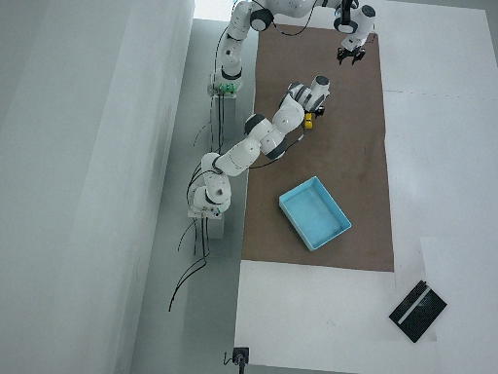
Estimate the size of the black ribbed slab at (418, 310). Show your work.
Actual size: about 25.9 cm
Endpoints: (401, 330), (434, 292)
Size in pixels = sqrt((434 - 401)^2 + (330 - 292)^2) = 50 px
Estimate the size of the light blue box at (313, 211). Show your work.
Actual size: about 32.7 cm
Endpoints: (296, 187), (331, 238)
Size in pixels = sqrt((331 - 296)^2 + (238 - 187)^2) = 62 px
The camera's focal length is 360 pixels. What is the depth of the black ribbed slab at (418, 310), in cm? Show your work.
Distance = focal length * actual size / size in pixels = 360 * 25.9 / 50 = 186.5 cm
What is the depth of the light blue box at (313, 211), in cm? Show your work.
Distance = focal length * actual size / size in pixels = 360 * 32.7 / 62 = 189.9 cm
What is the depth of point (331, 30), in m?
2.426
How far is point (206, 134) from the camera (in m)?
2.950
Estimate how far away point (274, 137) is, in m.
1.549
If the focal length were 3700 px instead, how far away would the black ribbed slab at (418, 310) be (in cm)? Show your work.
Distance = focal length * actual size / size in pixels = 3700 * 25.9 / 50 = 1916.6 cm
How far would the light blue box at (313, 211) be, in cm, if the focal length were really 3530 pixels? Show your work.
Distance = focal length * actual size / size in pixels = 3530 * 32.7 / 62 = 1861.8 cm
